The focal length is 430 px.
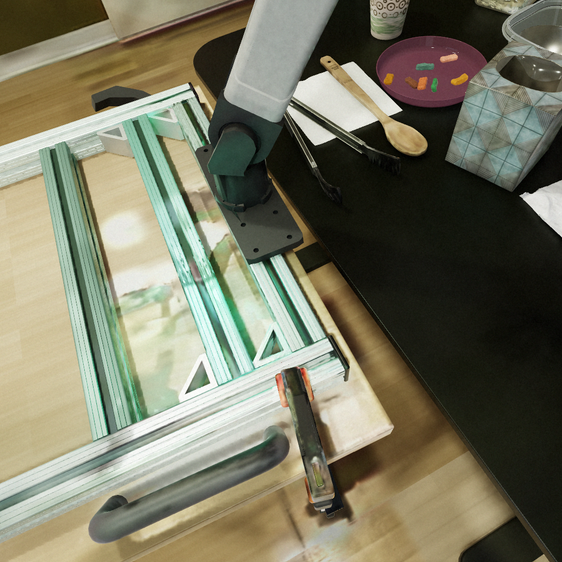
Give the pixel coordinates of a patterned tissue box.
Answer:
(509,145)

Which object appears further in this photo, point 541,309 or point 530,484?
point 541,309

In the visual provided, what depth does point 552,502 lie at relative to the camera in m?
0.409

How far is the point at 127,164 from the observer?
0.632 metres

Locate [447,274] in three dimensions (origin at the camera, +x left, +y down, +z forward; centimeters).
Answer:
(-21.2, -0.8, 54.9)

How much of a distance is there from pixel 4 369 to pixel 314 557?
0.864 m

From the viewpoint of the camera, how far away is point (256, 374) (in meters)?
0.408

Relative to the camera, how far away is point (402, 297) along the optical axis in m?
0.537

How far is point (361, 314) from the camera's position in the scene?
52.67 inches

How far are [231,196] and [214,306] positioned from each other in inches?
5.09

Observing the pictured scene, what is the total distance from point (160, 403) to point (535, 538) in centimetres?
37.9

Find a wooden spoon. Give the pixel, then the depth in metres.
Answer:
(413, 147), 0.659 metres

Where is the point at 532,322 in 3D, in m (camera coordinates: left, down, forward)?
(-0.294, 0.049, 0.505)

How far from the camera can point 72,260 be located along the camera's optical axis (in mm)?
500

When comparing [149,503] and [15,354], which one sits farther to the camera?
[15,354]

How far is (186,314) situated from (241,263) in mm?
90

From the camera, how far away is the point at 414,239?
58.2 cm

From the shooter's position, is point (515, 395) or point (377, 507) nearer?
point (515, 395)

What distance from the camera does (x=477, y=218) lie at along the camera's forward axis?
59.1 cm
